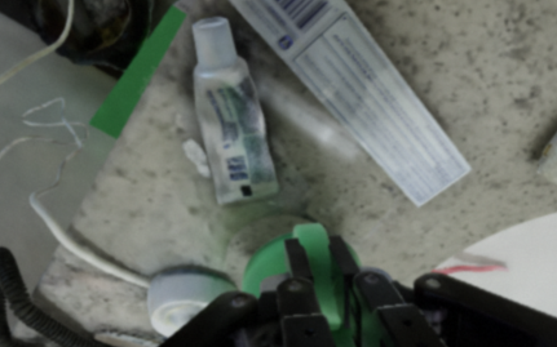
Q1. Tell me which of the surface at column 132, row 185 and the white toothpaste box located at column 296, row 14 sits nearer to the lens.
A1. The white toothpaste box located at column 296, row 14

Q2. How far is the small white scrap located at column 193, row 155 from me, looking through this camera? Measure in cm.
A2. 22.2 cm

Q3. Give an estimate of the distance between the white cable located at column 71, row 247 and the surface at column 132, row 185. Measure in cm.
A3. 5.2 cm

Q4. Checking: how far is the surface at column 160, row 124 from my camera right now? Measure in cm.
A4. 21.4 cm

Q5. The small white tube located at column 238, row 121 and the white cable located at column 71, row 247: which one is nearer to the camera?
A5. The small white tube

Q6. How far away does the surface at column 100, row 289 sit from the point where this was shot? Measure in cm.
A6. 26.9 cm

